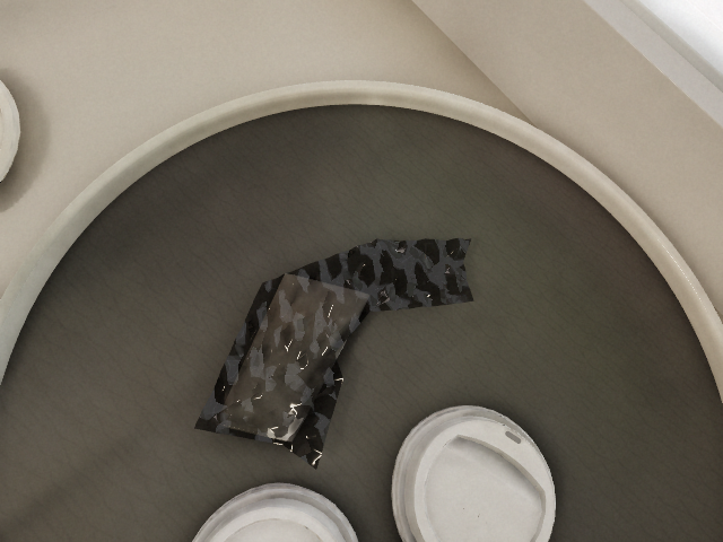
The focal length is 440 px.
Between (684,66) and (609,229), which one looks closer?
(684,66)

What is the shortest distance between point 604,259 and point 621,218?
34 mm

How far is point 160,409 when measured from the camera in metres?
0.239

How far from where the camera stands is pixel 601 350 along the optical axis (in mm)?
280

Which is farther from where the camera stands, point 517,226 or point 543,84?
point 543,84

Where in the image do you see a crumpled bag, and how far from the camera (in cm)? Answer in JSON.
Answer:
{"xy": [279, 382], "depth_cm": 23.9}

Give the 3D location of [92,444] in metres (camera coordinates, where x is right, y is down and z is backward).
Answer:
(-0.141, 0.091, -0.230)

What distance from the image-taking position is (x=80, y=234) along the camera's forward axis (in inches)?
10.38

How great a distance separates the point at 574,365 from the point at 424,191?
147 mm

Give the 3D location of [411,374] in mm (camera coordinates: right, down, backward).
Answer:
(30, 61, -261)

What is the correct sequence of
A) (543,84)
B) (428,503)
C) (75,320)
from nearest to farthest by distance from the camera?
(428,503) → (75,320) → (543,84)

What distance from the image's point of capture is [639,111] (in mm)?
286

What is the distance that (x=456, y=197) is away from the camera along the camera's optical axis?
0.303 m

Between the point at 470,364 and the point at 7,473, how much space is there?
253mm

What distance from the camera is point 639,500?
0.830 feet

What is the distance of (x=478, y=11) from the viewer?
0.341 metres

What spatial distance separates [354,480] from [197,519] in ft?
0.271

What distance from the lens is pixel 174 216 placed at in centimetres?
27.4
